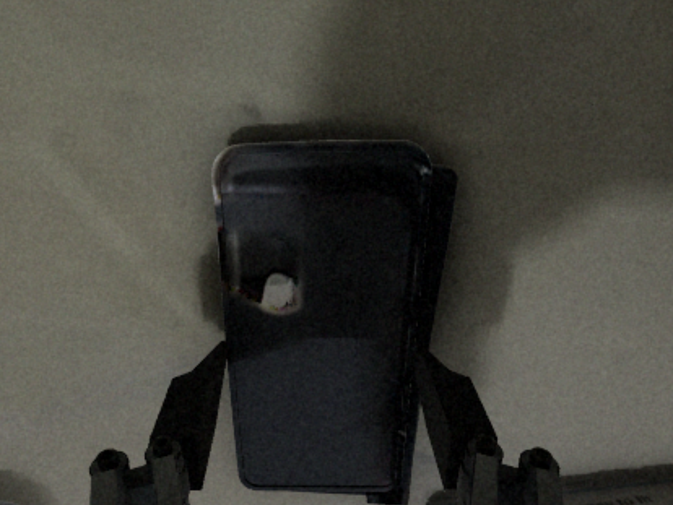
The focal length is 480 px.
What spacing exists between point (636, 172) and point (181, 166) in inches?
6.41

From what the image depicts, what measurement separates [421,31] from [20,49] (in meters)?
0.132

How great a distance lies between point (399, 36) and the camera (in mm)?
157

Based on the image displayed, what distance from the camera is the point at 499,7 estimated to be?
15.5 centimetres

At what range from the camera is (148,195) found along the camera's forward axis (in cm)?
17.4

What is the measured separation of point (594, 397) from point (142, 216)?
0.205m

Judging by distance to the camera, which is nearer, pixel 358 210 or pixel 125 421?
pixel 358 210

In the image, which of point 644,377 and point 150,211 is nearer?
point 150,211

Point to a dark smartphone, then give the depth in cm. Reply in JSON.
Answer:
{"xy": [332, 362], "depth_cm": 18.4}

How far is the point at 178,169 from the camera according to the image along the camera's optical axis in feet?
0.560

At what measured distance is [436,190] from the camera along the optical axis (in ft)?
0.544

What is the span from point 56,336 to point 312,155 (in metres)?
0.137

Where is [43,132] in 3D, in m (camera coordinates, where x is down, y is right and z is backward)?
(-0.042, -0.104, -0.164)

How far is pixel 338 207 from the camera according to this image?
0.161 m

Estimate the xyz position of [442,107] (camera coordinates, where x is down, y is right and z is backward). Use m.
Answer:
(-0.049, 0.036, -0.166)

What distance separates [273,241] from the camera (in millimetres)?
164

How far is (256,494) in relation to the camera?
23.2cm

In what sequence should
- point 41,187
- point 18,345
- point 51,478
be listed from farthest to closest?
point 51,478 → point 18,345 → point 41,187
